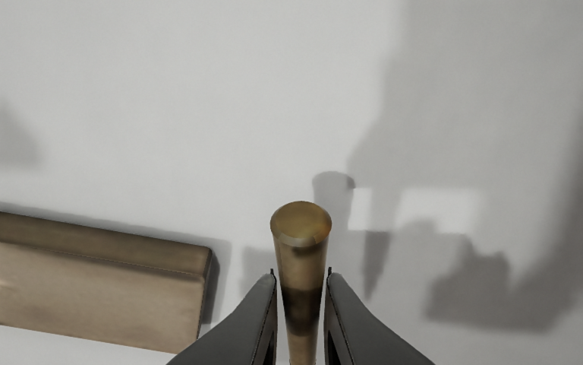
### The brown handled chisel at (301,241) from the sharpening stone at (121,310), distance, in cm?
12.5

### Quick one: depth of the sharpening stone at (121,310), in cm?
22.9

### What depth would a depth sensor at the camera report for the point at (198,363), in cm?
10.6

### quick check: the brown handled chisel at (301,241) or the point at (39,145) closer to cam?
brown handled chisel at (301,241)

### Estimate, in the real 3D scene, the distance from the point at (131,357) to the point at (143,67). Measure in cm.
16.0

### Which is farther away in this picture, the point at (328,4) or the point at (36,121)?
point at (36,121)

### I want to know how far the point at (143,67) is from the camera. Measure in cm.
18.2

